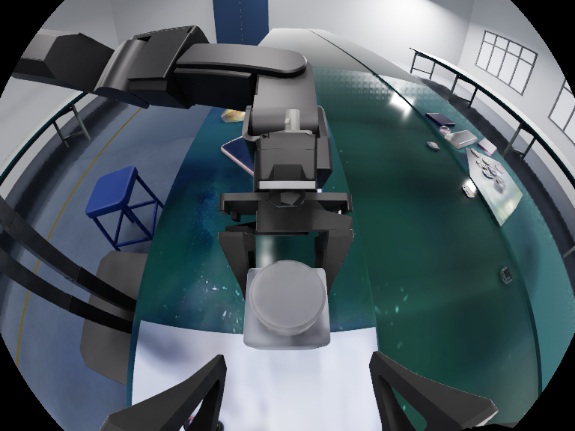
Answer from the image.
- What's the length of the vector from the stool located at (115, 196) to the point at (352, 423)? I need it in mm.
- Straight line: 1108 millimeters.
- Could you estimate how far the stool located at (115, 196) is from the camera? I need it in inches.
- The camera is 29.9 inches from the stool located at (115, 196).
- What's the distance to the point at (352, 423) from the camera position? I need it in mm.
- The point at (352, 423) sits about 164 millimeters away.
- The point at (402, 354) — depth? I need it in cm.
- Somewhere near 22.0 centimeters.
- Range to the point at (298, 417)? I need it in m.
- Looks like 0.174 meters.
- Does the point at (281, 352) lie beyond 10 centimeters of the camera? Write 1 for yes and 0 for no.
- 1
